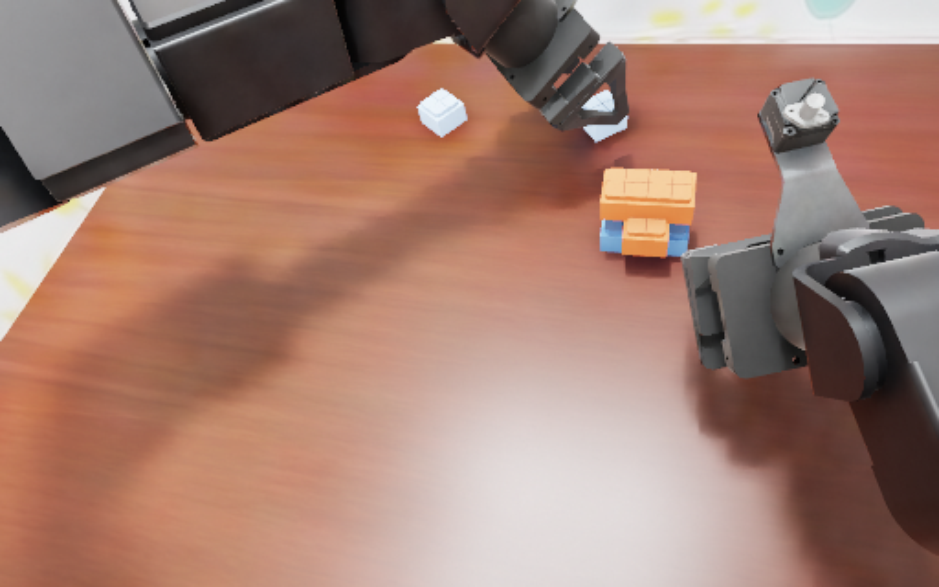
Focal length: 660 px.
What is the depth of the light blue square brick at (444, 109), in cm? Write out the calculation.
Physical size: about 4.1 cm
Edges: (423, 124), (459, 100)
Apparent size = sqrt((459 - 423)^2 + (124 - 100)^2) = 43 px
Distance from the camera = focal length * physical size / apparent size = 660 * 4.1 / 43 = 62.9 cm
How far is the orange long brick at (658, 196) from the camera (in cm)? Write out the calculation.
Physical size: about 6.2 cm
Edges: (601, 193), (694, 198)
Apparent size = sqrt((694 - 601)^2 + (198 - 193)^2) = 93 px
Distance from the camera = focal length * physical size / apparent size = 660 * 6.2 / 93 = 44.0 cm
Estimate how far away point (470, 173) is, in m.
0.579
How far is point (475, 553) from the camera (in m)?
0.403
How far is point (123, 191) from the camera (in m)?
0.646
